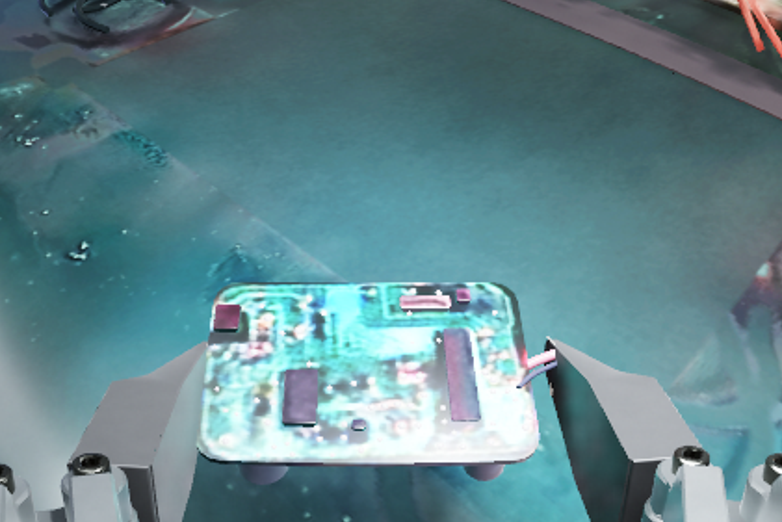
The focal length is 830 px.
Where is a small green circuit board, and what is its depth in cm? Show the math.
Position in the image: (363, 363)
Edges: (202, 383), (531, 383)
Size in pixels = 531 − 202 = 329 px
Real size ≈ 6.3 cm
Distance = focal length × real size ÷ size in pixels = 830 × 6.3 ÷ 329 = 15.9 cm
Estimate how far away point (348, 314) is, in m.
0.17
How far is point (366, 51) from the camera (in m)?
0.42
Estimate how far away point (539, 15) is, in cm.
44.5
